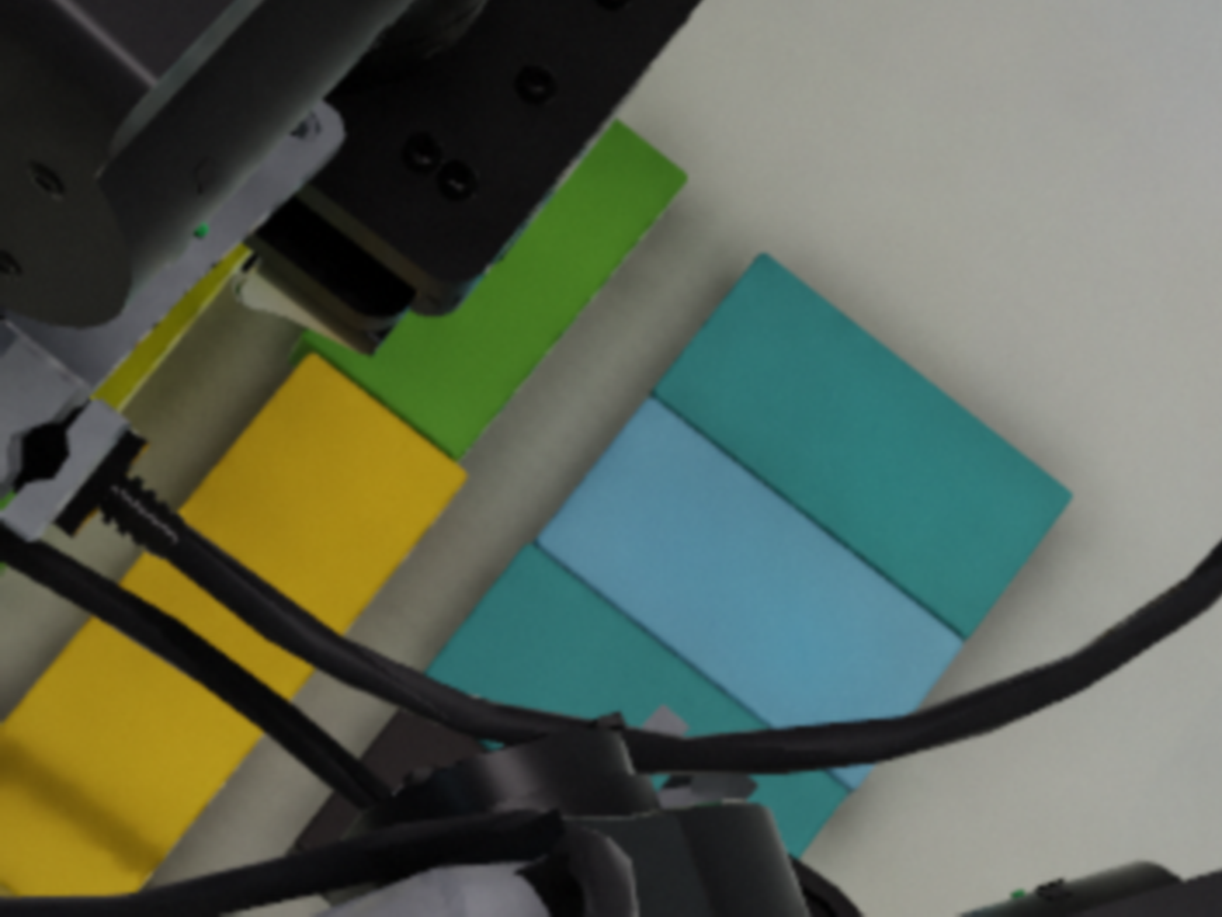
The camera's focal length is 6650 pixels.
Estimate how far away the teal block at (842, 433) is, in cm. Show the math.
True size ≈ 6.2 cm
Endpoints: (701, 327), (1020, 566)
Apparent size = √((1020 - 701)² + (566 - 327)²) = 399 px
Distance from the camera = focal length · true size / apparent size = 6650 · 6.2 / 399 = 103.3 cm
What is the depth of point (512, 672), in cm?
100.7
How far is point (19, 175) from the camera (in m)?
0.783
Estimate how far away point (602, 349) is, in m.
1.043
